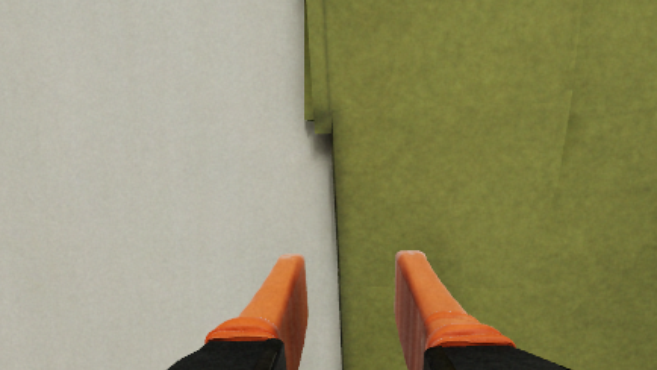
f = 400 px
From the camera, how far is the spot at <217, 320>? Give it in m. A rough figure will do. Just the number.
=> 0.19
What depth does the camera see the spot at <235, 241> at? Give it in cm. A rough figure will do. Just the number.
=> 17
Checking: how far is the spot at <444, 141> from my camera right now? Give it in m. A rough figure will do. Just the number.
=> 0.14
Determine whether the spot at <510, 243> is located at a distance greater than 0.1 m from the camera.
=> Yes.
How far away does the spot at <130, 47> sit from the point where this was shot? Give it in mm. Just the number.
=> 152
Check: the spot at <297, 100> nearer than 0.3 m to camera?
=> Yes.
